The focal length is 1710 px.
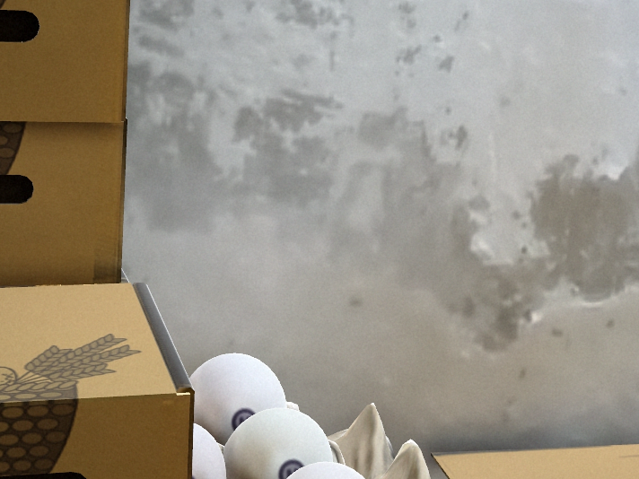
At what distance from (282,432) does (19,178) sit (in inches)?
5.55

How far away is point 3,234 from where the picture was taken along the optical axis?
58.5cm

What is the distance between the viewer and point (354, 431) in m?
0.73

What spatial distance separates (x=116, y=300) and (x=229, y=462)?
0.10 meters

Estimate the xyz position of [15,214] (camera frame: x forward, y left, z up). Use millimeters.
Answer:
(584, 103, 8)

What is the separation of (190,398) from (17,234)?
113mm

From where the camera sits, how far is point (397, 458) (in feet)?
2.29

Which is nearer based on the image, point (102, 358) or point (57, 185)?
point (102, 358)

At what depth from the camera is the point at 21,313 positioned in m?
0.56

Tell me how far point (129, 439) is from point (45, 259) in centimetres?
10.8

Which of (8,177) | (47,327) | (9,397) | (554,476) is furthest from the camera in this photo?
(554,476)

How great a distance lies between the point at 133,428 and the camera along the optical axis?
50.5cm

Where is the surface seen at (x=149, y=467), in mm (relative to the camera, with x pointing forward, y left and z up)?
(511, 51, -68)

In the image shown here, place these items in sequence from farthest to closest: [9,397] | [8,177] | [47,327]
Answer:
1. [8,177]
2. [47,327]
3. [9,397]

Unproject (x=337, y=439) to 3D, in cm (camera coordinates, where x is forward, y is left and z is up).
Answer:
(73.9, -0.8, -8.6)

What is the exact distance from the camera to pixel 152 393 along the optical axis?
0.50 m

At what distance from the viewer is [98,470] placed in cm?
50.7

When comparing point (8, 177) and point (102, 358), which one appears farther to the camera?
point (8, 177)

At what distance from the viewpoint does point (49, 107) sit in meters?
0.57

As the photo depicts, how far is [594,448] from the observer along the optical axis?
2.631ft

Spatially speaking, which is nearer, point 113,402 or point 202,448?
point 113,402

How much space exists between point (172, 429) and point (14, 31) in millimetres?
148

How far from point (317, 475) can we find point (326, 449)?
0.04m
